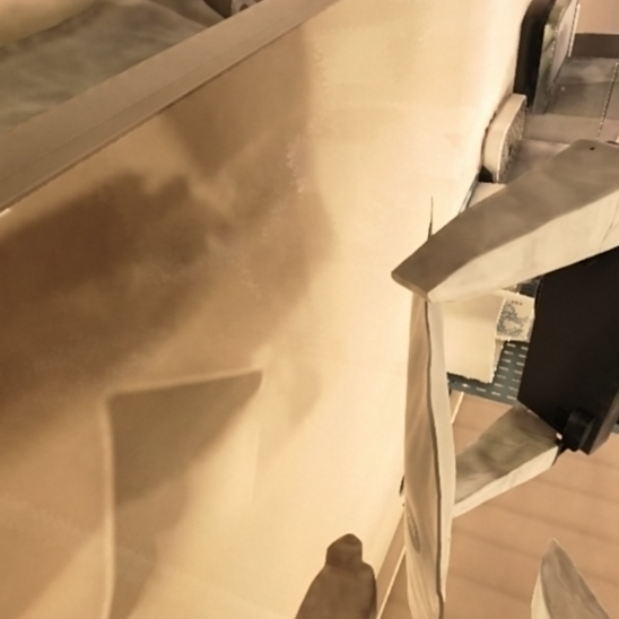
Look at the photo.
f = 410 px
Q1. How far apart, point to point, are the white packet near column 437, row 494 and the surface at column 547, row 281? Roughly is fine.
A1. 5 inches.

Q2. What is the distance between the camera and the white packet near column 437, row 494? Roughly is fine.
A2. 2 inches.

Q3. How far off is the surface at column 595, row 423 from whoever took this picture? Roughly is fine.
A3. 5 inches.

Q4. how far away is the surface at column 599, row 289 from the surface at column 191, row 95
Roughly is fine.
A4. 7 inches.

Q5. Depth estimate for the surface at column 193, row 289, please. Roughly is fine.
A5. 9 inches.

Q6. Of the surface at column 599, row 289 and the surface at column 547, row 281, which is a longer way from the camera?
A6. The surface at column 547, row 281.

